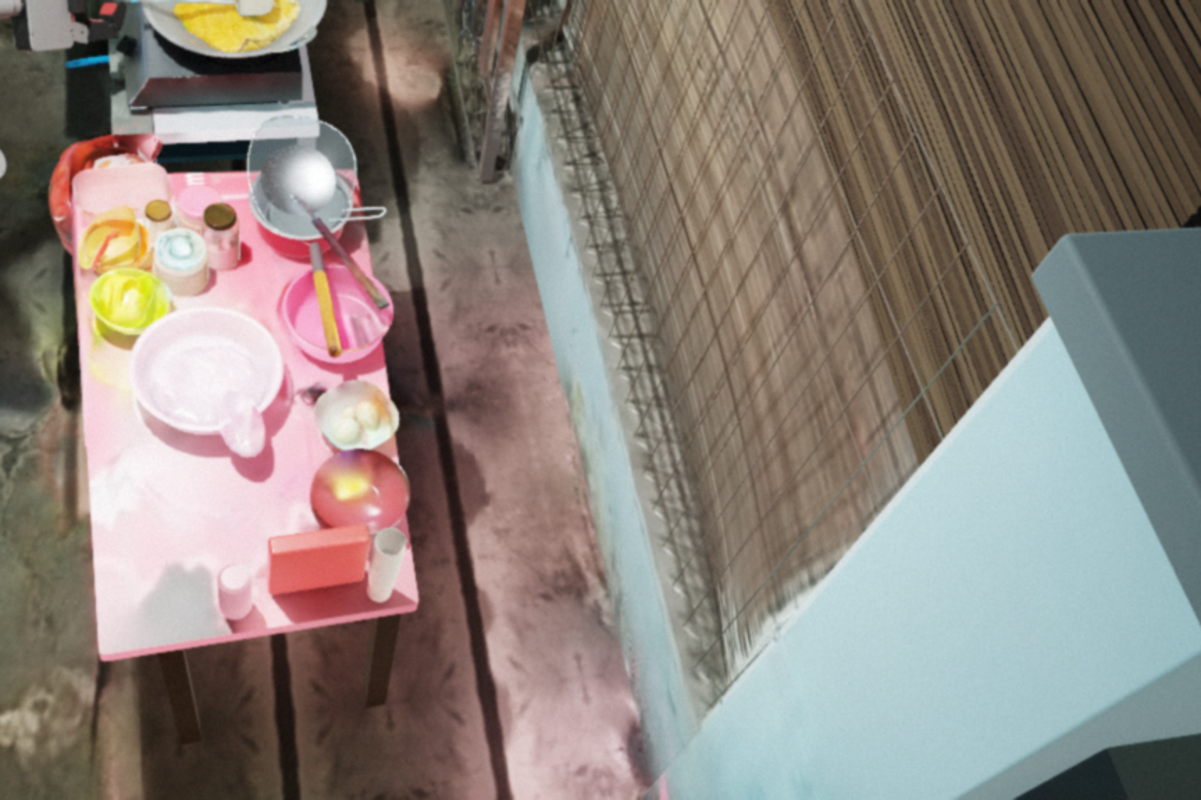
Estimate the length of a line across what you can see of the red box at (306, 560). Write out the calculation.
Real size ≈ 17.0 cm
Edges: (266, 566), (368, 552)
Size in the image = √((368 - 266)² + (566 - 552)²) = 103 px
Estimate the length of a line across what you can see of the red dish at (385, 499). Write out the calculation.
Real size ≈ 17.7 cm
Edges: (313, 481), (409, 499)
Size in the image = √((409 - 313)² + (499 - 481)²) = 98 px
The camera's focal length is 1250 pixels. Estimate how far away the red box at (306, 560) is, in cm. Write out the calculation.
Distance from the camera = focal length × real size / size in the image = 1250 × 17.0 / 103 = 206.3 cm
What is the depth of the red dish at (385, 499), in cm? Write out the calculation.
Distance from the camera = focal length × real size / size in the image = 1250 × 17.7 / 98 = 225.8 cm
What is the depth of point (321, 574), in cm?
215.5
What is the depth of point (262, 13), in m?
2.633
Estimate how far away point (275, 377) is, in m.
2.353
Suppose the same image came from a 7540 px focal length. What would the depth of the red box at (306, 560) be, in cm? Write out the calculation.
Distance from the camera = focal length × real size / size in the image = 7540 × 17.0 / 103 = 1244.5 cm
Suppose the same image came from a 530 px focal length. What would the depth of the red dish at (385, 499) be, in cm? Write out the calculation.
Distance from the camera = focal length × real size / size in the image = 530 × 17.7 / 98 = 95.7 cm
